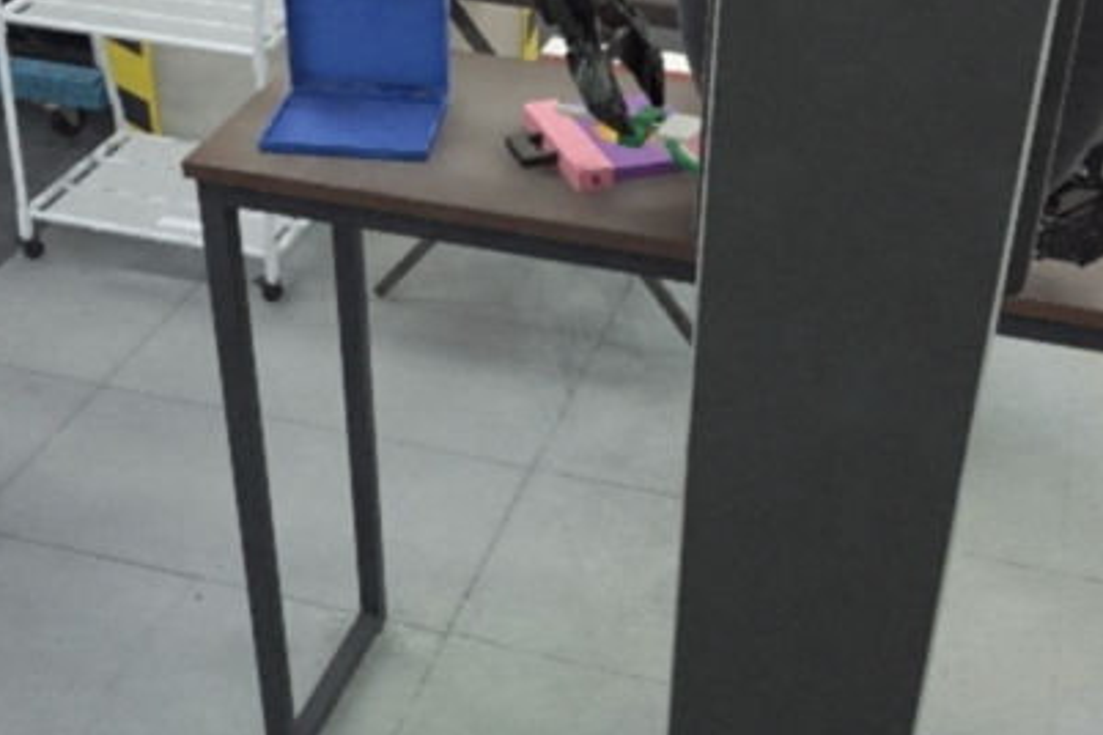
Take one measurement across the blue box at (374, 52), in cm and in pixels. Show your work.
Actual size ≈ 16.9 cm
Opposite edges: (288, 47), (449, 58)
Size in pixels = √((449 − 288)² + (58 − 47)²) = 161 px
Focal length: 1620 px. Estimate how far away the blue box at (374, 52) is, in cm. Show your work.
Depth = focal length × actual size ÷ size in pixels = 1620 × 16.9 ÷ 161 = 170.0 cm
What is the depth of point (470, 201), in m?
1.511
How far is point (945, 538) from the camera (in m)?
0.855
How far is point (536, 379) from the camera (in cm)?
284.2
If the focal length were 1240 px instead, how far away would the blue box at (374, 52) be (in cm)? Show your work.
Depth = focal length × actual size ÷ size in pixels = 1240 × 16.9 ÷ 161 = 130.2 cm
